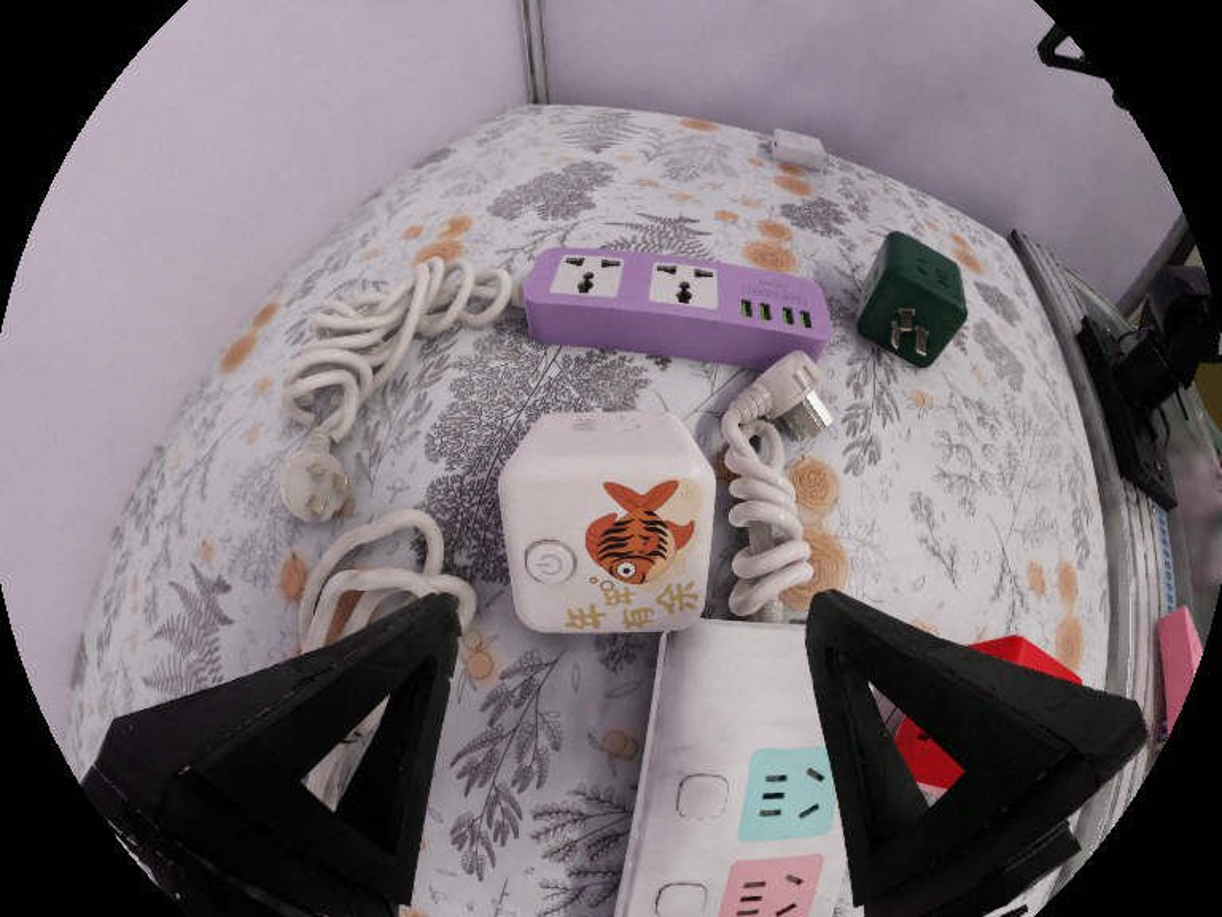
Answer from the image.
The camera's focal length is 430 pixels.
Am I right that the white cube plug adapter at 634,507 is wider than 3 centimetres?
A: Yes
B: No
Answer: A
Between the white cube plug adapter at 634,507 and the white block at 804,158, what's the distance?
A: 43.6 centimetres
B: 90.6 centimetres
Answer: A
For the white block at 804,158 and the purple power strip at 712,323, whose distance to the camera is larger?
A: the purple power strip
B: the white block
Answer: B
Tell which is farther away: the white cube plug adapter at 634,507 or the dark green plug adapter at 896,296.
A: the white cube plug adapter
B: the dark green plug adapter
Answer: B
